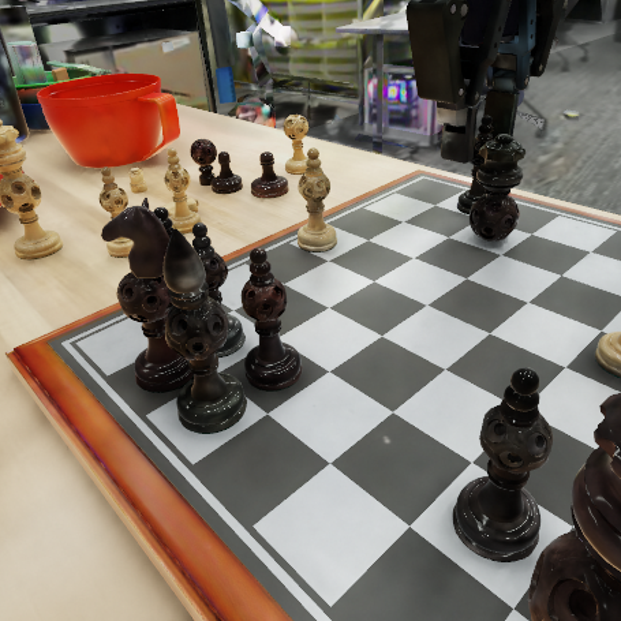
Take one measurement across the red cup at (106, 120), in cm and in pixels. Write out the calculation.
Real size: about 14.1 cm
Endpoints: (52, 130), (177, 109)
Apparent size = sqrt((177 - 52)^2 + (130 - 109)^2) = 127 px
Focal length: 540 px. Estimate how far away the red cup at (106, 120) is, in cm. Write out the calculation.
Distance = focal length * real size / apparent size = 540 * 14.1 / 127 = 60.0 cm
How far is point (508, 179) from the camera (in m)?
0.334
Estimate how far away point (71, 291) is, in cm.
38.7
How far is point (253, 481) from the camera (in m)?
0.212
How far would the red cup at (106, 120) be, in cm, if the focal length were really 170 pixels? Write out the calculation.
Distance = focal length * real size / apparent size = 170 * 14.1 / 127 = 18.9 cm
